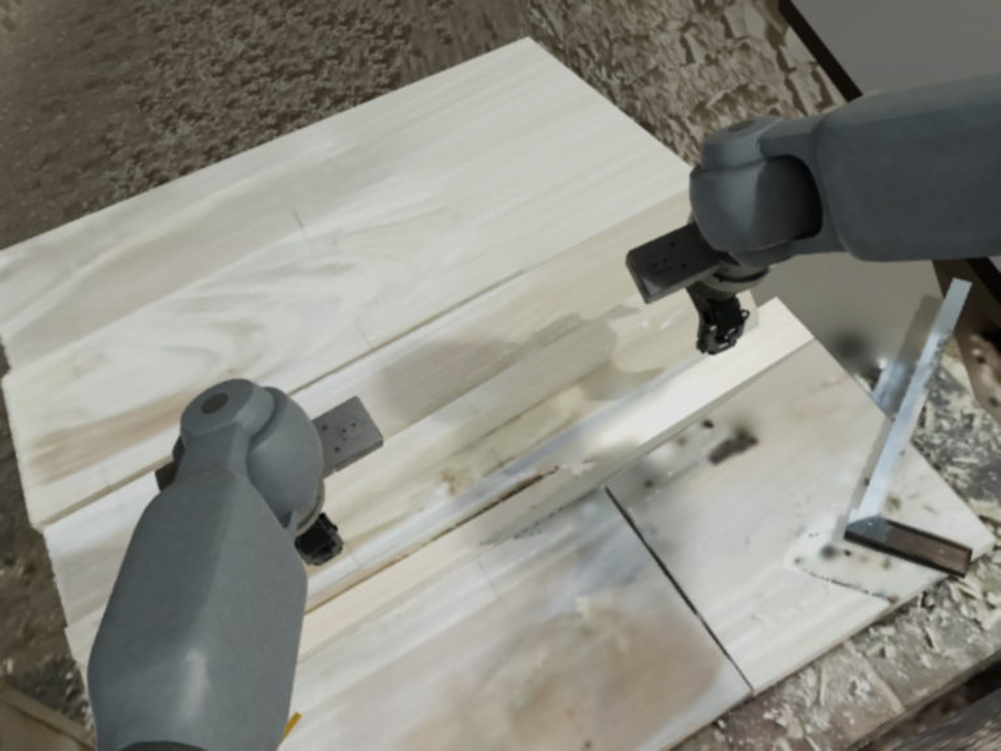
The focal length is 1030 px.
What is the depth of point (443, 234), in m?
1.224
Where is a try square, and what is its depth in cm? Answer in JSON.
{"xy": [942, 554], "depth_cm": 90.7}
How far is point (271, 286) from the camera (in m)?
1.225
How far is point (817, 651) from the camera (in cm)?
89.9
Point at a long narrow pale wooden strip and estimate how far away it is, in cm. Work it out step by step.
Position in the image: (413, 460)
Opposite edges: (491, 379), (513, 417)
Span in pixels = √((513 - 491)² + (417 - 379)²) = 44 px
True span ≈ 4.5 cm
Distance from the camera = focal length · true span / span in pixels = 1030 · 4.5 / 44 = 105.3 cm
